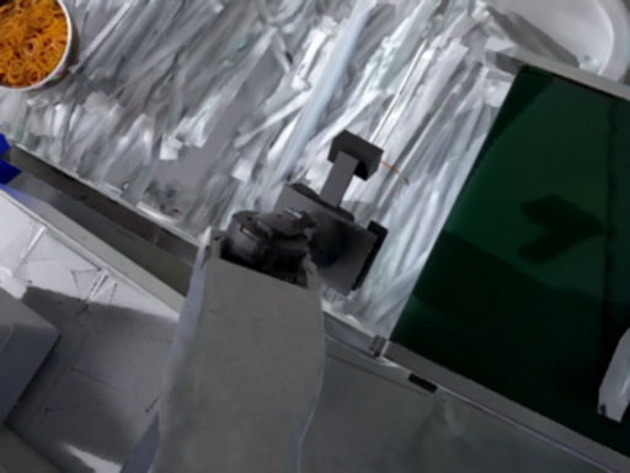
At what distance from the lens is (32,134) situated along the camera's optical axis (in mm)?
953

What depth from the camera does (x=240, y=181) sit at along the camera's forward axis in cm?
95.1

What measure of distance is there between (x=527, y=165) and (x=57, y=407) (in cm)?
72.7

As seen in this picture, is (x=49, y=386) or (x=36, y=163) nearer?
(x=36, y=163)

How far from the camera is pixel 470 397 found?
741mm

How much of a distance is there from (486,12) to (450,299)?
15.13 inches

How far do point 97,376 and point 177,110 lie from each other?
40.8cm

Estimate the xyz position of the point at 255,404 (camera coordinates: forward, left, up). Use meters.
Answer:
(0.468, 0.036, -0.103)

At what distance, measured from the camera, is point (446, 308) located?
0.773 m

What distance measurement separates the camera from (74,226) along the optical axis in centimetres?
128.9

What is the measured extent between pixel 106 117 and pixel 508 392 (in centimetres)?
56.3

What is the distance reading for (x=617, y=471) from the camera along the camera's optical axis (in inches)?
27.67

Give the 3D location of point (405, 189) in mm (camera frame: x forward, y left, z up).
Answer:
(913, -108, 57)

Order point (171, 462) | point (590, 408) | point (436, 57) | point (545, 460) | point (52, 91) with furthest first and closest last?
point (545, 460)
point (52, 91)
point (436, 57)
point (590, 408)
point (171, 462)

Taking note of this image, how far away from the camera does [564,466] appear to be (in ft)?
3.803

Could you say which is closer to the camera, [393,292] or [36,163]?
[393,292]

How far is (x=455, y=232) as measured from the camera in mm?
789
